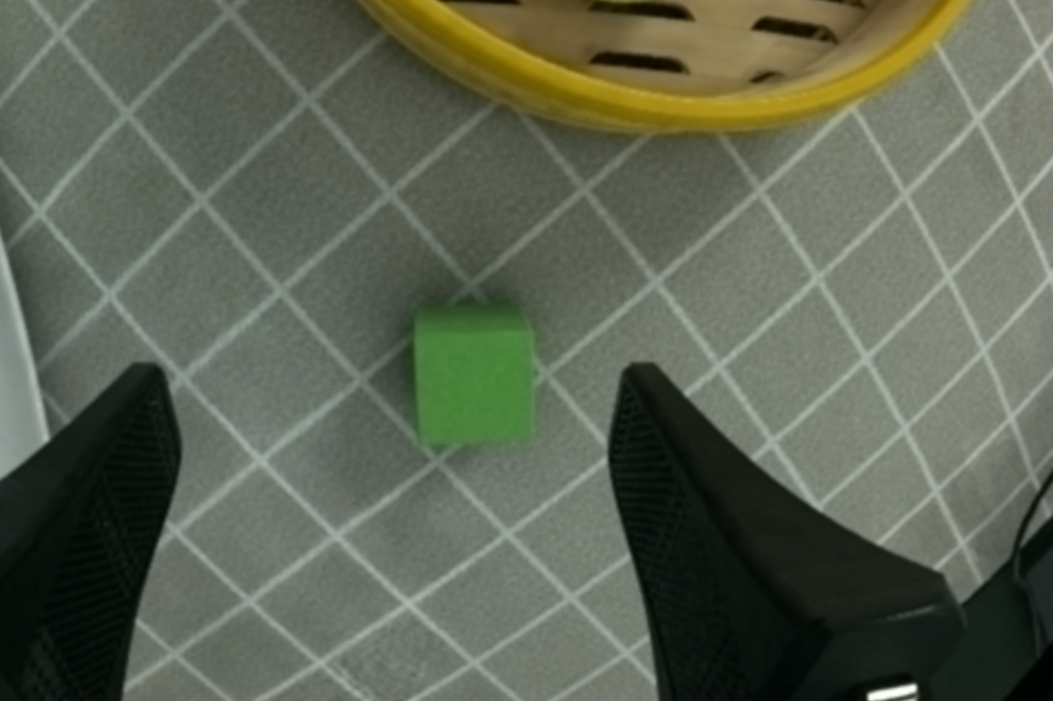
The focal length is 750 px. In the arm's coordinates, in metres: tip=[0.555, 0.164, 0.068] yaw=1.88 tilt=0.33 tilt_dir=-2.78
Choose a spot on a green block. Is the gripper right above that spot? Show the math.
Green block: pixel (455, 395)
Going straight down, the gripper lands at: (409, 282)
Offset right in the image ≈ 0.014 m
Offset up in the image ≈ -0.026 m
Image right, in the arm's axes = (cos(yaw), sin(yaw)) = (cos(1.88), sin(1.88)) = (-0.304, 0.953)
Image up, in the arm's axes = (-sin(yaw), cos(yaw)) = (-0.953, -0.304)
Move = offset right × image right + offset up × image up = 0.014 × (-0.304, 0.953) + (-0.026) × (-0.953, -0.304) = (0.021, 0.021) m
New position = tip + move = (0.555, 0.164) + (0.021, 0.021) = (0.576, 0.185) m
Distance to move = √(0.021² + 0.021²) = 0.030 m
Lined up (within 0.02 m)? 0.030 ≥ 0.02, so no
